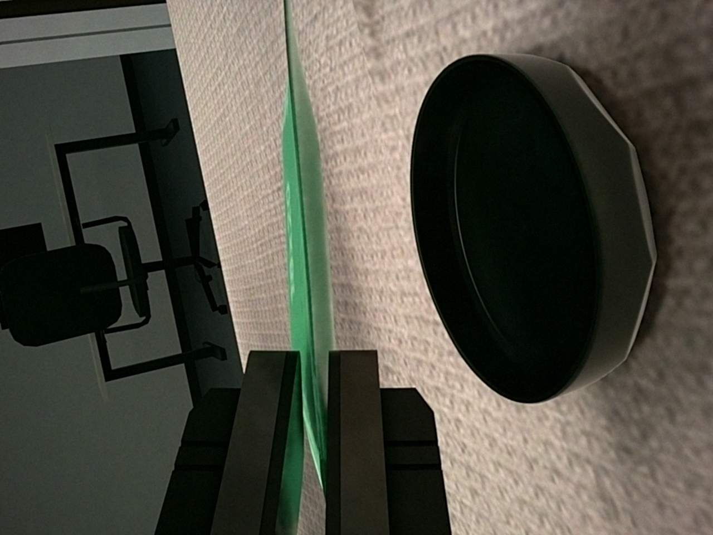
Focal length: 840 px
forward reach from the gripper tips to the black dish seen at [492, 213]: 4.2 in
the black dish horizontal side vs hand: Right
